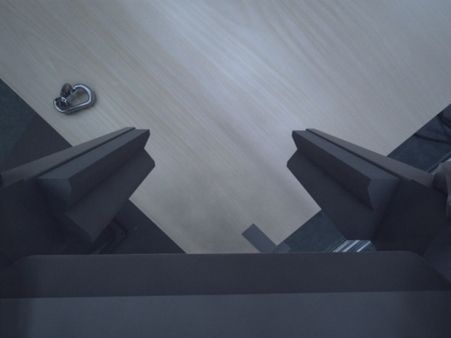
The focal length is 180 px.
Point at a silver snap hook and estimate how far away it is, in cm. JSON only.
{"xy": [76, 87], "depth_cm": 19.6}
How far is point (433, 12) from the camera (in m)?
0.16
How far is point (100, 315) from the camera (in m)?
0.02
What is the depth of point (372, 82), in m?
0.18
